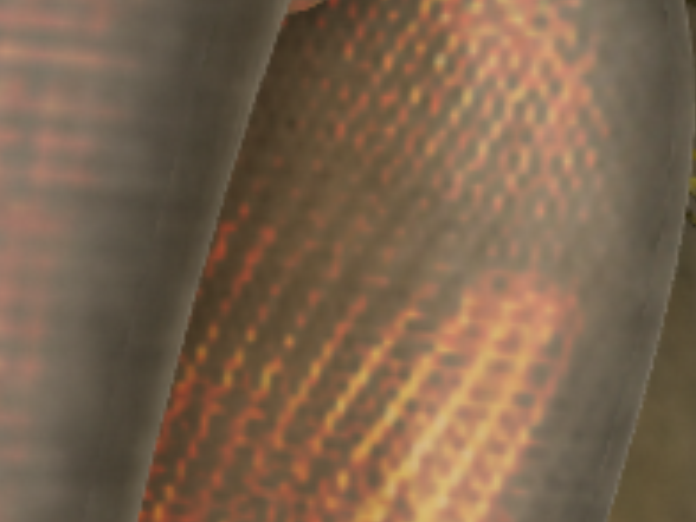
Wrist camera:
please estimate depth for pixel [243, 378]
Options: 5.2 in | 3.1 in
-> 3.1 in
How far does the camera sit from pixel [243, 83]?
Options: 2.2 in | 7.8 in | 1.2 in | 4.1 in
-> 2.2 in
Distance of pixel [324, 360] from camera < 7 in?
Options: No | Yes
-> Yes
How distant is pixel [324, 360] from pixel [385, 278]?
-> 0.2 in
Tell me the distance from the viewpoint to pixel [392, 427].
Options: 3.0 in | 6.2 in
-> 3.0 in
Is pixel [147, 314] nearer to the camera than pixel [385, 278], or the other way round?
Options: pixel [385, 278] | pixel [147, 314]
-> pixel [147, 314]
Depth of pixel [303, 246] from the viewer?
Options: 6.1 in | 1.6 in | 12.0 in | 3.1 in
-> 3.1 in
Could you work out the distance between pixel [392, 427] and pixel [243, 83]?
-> 1.0 in
